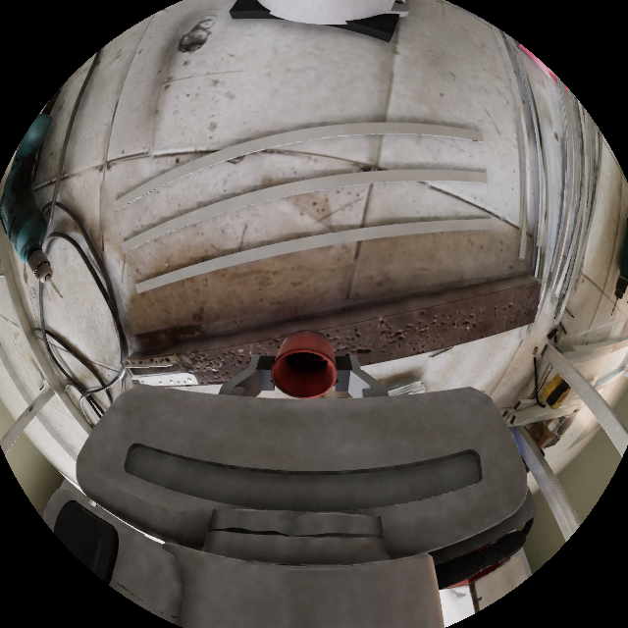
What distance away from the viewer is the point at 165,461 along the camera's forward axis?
67 millimetres

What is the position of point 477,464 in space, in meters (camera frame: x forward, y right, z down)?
(0.063, 0.065, 0.060)

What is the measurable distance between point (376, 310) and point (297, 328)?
79mm

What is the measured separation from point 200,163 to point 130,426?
217 millimetres

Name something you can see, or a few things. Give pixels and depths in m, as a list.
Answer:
- grey metal strip (374, 130): 0.162 m
- red plastic cap (301, 365): 0.163 m

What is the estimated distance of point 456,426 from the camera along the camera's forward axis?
0.080m

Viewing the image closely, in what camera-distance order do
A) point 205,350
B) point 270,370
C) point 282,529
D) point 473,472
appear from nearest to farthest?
1. point 282,529
2. point 473,472
3. point 270,370
4. point 205,350

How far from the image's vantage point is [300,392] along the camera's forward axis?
0.484ft

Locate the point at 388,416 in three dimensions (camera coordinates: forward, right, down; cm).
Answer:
(9.0, 3.2, 4.4)

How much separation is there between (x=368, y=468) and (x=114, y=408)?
0.385 ft

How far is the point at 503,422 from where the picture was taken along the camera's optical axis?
0.251 feet

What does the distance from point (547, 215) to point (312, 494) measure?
372 mm

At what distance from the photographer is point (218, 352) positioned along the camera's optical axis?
22.7 centimetres

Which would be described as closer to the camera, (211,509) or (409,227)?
(211,509)

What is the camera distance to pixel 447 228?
7.89 inches

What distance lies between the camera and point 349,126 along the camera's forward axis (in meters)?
0.161

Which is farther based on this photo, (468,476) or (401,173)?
(401,173)

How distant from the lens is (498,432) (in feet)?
0.236
